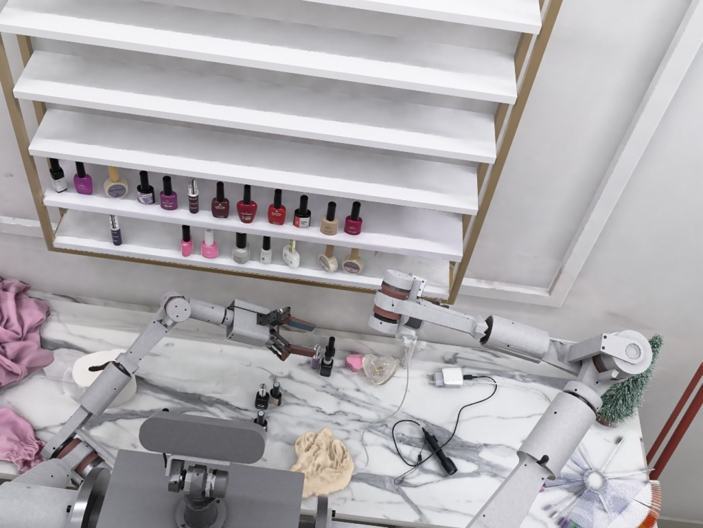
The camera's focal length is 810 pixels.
From the look of it, the beige cloth located at column 330, row 456 is 181 cm from the camera.
From the look of it, the point at column 382, row 210 is 162 cm from the camera.
From the look of it, the point at column 296, row 263 is 165 cm from the camera.
From the look of it, the point at column 615, row 460 is 191 cm from the camera.
